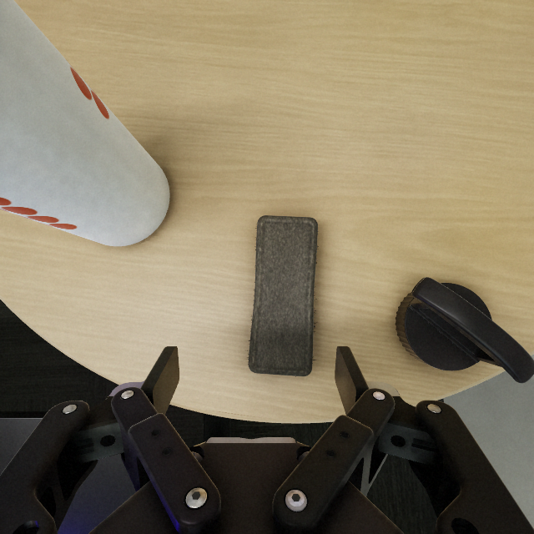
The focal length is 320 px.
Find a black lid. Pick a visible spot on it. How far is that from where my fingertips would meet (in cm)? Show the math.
Where the fingertips would meet: at (257, 349), depth ~ 18.3 cm
Black lid: at (460, 334), depth ~ 24.4 cm
Forward = object depth - fingertip depth = 24.4 - 18.3 = 6.1 cm
Right of the fingertips ~ 15.4 cm
Down from the fingertips ~ 0.4 cm
Straight-line distance = sqrt(forward**2 + right**2 + down**2) = sqrt(6.1**2 + 15.4**2 + 0.4**2) = 16.6 cm
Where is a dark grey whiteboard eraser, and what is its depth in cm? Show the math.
Position in the image: (294, 257)
Edge pixels: (280, 375), (288, 216)
Apparent size = sqrt((288 - 280)**2 + (375 - 216)**2) = 159 px
Actual size ~ 12.5 cm
Depth = focal length * actual size / apparent size = 320 * 12.5 / 159 = 25.2 cm
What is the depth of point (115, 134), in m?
0.194
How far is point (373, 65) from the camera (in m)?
0.300
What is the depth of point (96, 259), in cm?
29.0
